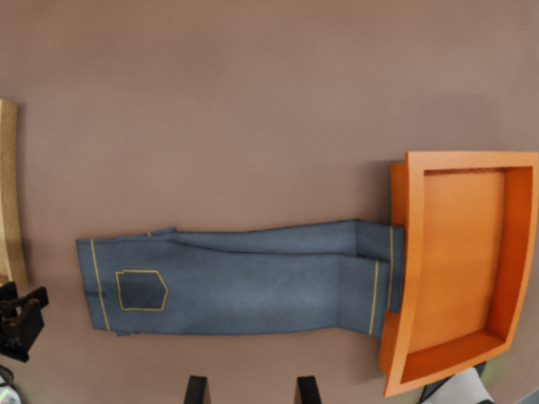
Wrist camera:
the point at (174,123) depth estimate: 14.3 inches
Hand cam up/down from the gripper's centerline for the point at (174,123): up
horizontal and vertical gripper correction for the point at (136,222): left 6.0 inches, then up 0.3 inches
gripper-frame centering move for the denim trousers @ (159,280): left 4.8 inches, then down 2.8 inches
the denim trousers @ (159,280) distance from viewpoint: 14.8 inches
